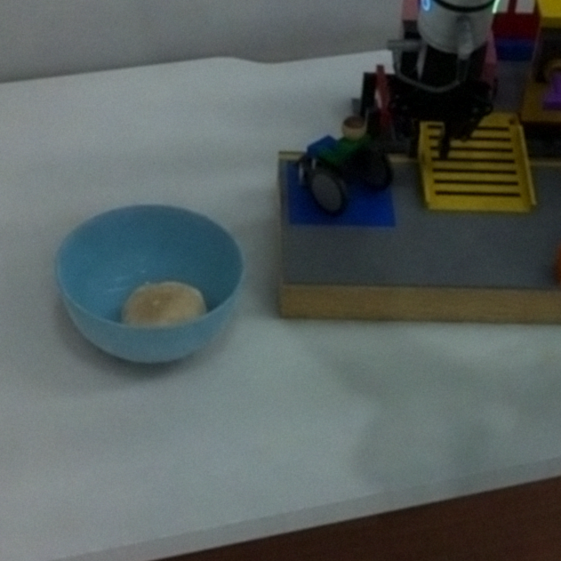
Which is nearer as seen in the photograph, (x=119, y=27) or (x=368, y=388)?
(x=368, y=388)

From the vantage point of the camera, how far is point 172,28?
142.3cm

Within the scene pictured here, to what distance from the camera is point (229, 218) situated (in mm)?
1261

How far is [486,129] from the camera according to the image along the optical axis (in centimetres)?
128.0

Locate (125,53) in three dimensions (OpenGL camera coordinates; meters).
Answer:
(-0.159, 0.232, -1.426)

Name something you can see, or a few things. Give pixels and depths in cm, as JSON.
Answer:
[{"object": "blue bowl", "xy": [205, 252], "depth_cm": 115.4}, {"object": "wheelchair", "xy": [327, 167], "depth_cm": 117.5}, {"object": "purple t-shaped toy", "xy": [548, 102], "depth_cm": 119.7}]

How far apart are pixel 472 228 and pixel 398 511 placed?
0.850m

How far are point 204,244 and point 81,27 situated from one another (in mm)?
353

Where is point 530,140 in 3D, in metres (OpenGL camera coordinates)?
(0.245, 0.138, -1.369)

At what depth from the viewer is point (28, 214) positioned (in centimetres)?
125.0

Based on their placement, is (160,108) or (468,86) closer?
(468,86)

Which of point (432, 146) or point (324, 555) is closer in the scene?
point (432, 146)

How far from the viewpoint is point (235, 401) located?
1.089m

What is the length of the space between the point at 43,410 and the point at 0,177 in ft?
0.993

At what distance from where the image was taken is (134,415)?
1072 millimetres

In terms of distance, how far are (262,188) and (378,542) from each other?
2.567 feet

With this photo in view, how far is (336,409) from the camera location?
108.9cm

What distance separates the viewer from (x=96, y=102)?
54.61 inches
